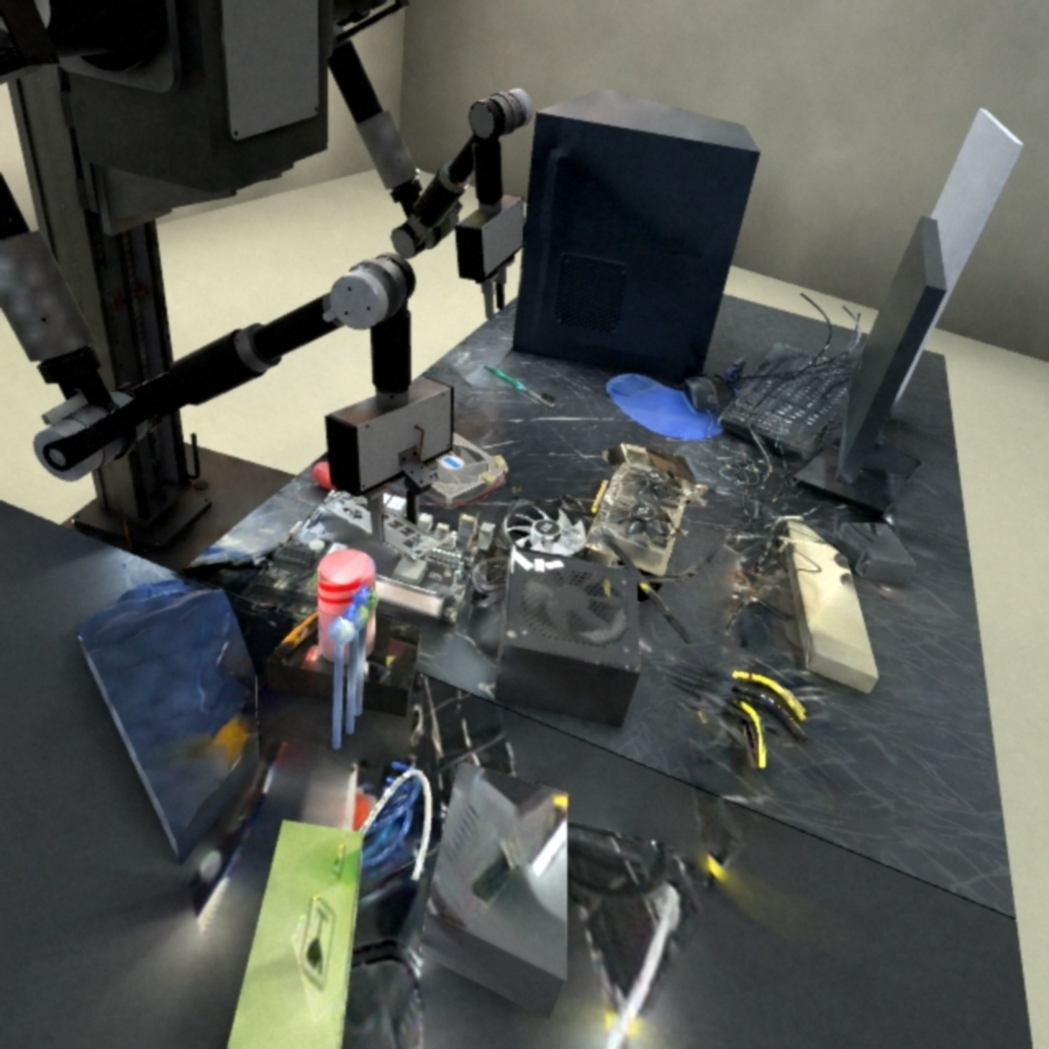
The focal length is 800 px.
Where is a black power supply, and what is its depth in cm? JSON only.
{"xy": [595, 644], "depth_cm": 82.1}
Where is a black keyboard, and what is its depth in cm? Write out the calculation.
Position in the image: (805, 412)
Edge pixels: (746, 381), (833, 415)
Span in the image = sqrt((833 - 746)**2 + (415 - 381)**2) = 93 px
Actual span ~ 17.4 cm
Distance = focal length * actual span / span in the image = 800 * 17.4 / 93 = 149.7 cm
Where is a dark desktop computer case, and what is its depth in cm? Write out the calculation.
Position in the image: (613, 199)
Edge pixels: (609, 367), (653, 101)
Span in the image = sqrt((653 - 609)**2 + (367 - 101)**2) = 270 px
Actual span ~ 48.7 cm
Distance = focal length * actual span / span in the image = 800 * 48.7 / 270 = 144.3 cm
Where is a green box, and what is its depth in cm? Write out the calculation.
Position in the image: (320, 859)
Edge pixels: (255, 934), (352, 944)
Span in the image = sqrt((352 - 255)**2 + (944 - 934)**2) = 98 px
Actual span ~ 7.0 cm
Distance = focal length * actual span / span in the image = 800 * 7.0 / 98 = 57.1 cm
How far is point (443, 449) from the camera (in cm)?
94.1
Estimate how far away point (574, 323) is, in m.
1.501
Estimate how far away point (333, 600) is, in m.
0.755
